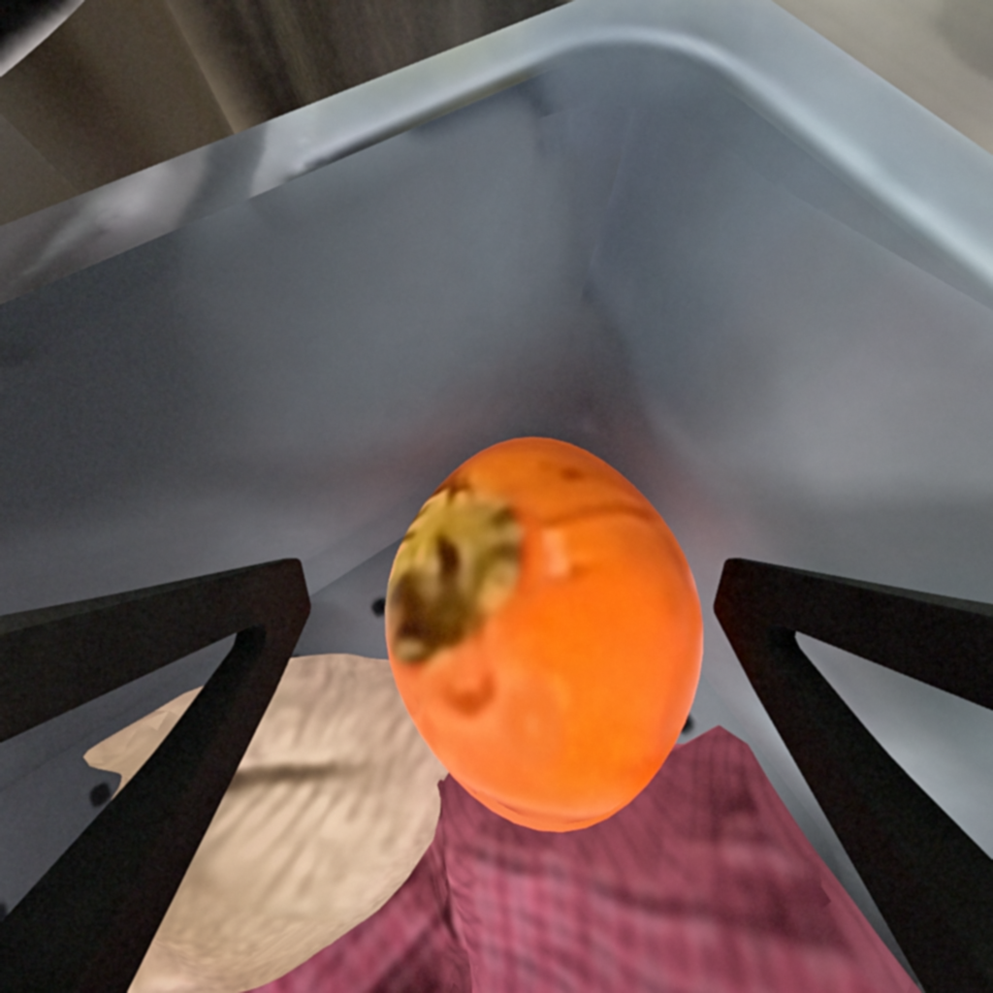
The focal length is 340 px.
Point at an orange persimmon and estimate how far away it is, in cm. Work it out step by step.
Position in the image: (539, 539)
Edges: (420, 508), (667, 755)
Size in pixels = √((667 − 420)² + (755 − 508)²) = 349 px
Physical size ≈ 6.8 cm
Depth = focal length × physical size ÷ size in pixels = 340 × 6.8 ÷ 349 = 6.6 cm
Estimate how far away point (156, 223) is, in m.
0.042
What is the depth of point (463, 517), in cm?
7.2
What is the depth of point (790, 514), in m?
0.070
